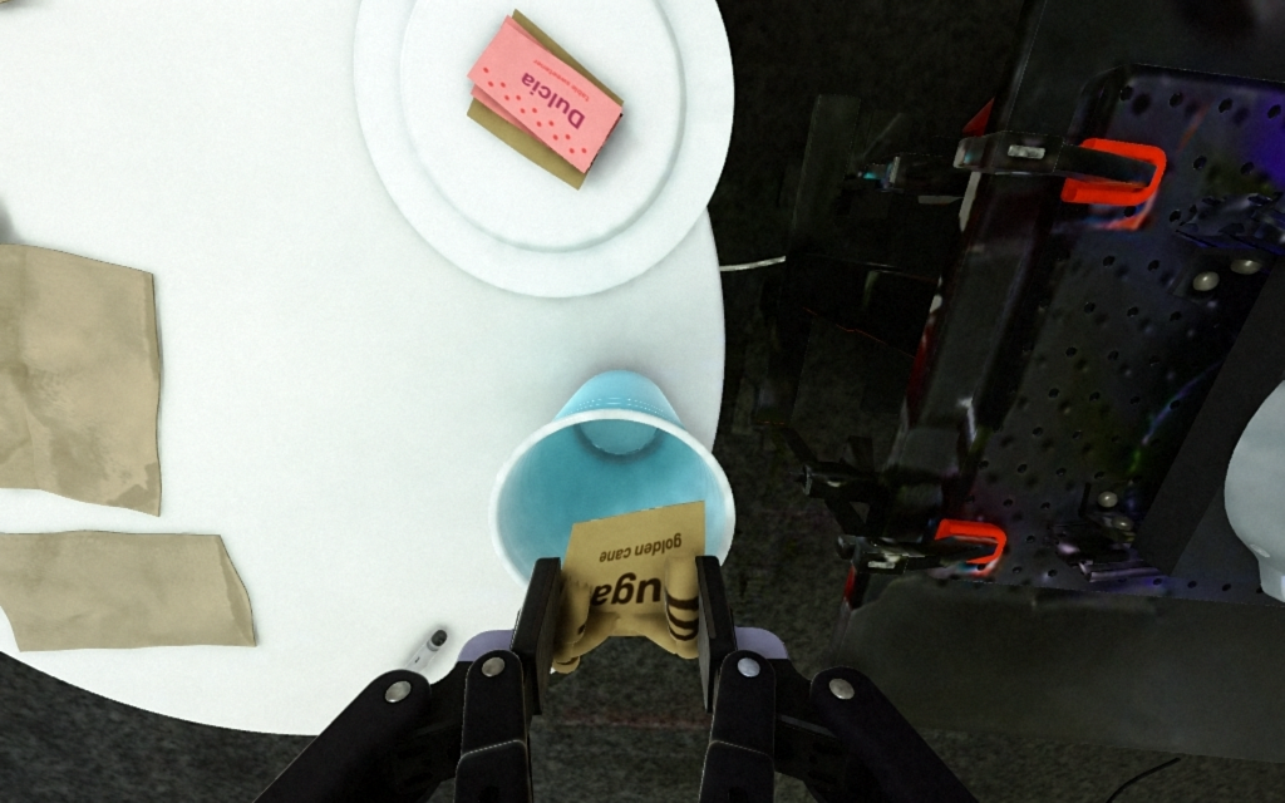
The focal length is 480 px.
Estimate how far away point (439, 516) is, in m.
0.324
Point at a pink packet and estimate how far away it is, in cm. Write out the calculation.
Pixel: (571, 117)
Edges: (523, 124), (569, 66)
Apparent size = √((569 − 523)² + (124 − 66)²) = 74 px
Actual size ≈ 3.2 cm
Depth = focal length × actual size ÷ apparent size = 480 × 3.2 ÷ 74 = 20.8 cm
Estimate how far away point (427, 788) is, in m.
0.104
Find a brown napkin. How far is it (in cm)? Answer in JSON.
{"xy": [84, 594], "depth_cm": 33.3}
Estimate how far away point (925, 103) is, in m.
0.873
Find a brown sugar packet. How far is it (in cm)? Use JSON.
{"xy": [497, 129], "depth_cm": 23.3}
